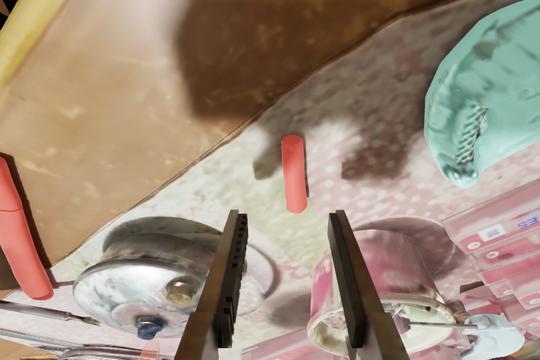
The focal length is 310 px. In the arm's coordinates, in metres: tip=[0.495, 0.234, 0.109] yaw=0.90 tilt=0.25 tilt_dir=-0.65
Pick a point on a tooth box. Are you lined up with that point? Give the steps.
Tooth box: pixel (514, 265)
Spot straight below the gripper: (286, 188)
Gap right in the picture ~ 0.137 m
Gap up in the picture ~ -0.058 m
Picture right, in the arm's axes = (cos(yaw), sin(yaw)) = (cos(0.90), sin(0.90)) = (0.622, 0.783)
Picture up, in the arm's axes = (-sin(yaw), cos(yaw)) = (-0.783, 0.622)
Move = gap right * picture right + gap up * picture up = 0.137 * (0.622, 0.783) + (-0.058) * (-0.783, 0.622) = (0.131, 0.071) m
New position = tip + move = (0.495, 0.234) + (0.131, 0.071) = (0.626, 0.305) m
Distance to move = sqrt(0.131**2 + 0.071**2) = 0.149 m
Lined up (within 0.02 m)? 0.149 >= 0.02, so no
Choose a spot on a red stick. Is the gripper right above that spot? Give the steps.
Red stick: pixel (17, 253)
Spot straight below the gripper: (286, 188)
Gap right in the picture ~ -0.158 m
Gap up in the picture ~ -0.053 m
Picture right, in the arm's axes = (cos(yaw), sin(yaw)) = (cos(0.90), sin(0.90)) = (0.622, 0.783)
Picture up, in the arm's axes = (-sin(yaw), cos(yaw)) = (-0.783, 0.622)
Move = gap right * picture right + gap up * picture up = -0.158 * (0.622, 0.783) + (-0.053) * (-0.783, 0.622) = (-0.057, -0.157) m
New position = tip + move = (0.495, 0.234) + (-0.057, -0.157) = (0.438, 0.077) m
Distance to move = sqrt((-0.057)**2 + (-0.157)**2) = 0.167 m
Lined up (within 0.02 m)? 0.167 >= 0.02, so no
